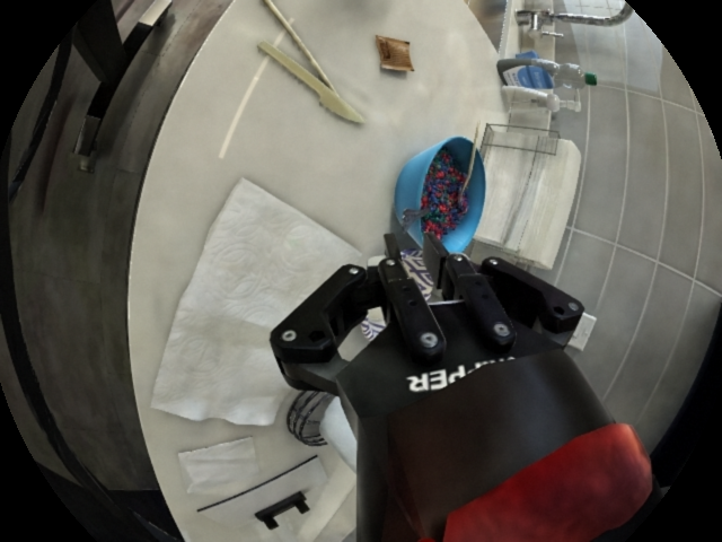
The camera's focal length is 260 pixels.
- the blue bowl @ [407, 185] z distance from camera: 297 millimeters
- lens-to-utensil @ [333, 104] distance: 232 millimeters
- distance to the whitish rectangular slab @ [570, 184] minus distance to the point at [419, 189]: 62 millimeters
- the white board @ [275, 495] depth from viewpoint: 412 millimeters
